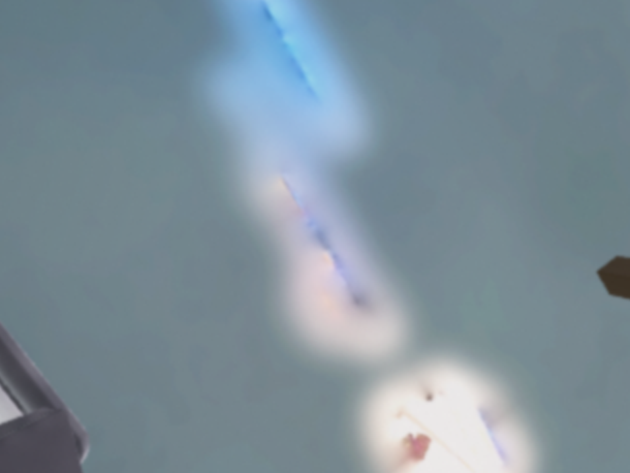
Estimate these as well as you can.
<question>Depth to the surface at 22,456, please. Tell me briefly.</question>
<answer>79 millimetres from the camera.</answer>
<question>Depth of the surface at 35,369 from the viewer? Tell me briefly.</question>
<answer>It's about 743 millimetres away.</answer>
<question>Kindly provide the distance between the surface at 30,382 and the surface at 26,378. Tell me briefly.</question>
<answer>Best guess: 5 millimetres.</answer>
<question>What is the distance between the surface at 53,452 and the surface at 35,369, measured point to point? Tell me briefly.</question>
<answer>Roughly 708 millimetres.</answer>
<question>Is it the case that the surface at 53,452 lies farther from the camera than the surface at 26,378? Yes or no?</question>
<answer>No.</answer>
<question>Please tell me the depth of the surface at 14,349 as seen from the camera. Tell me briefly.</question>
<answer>Its depth is about 728 millimetres.</answer>
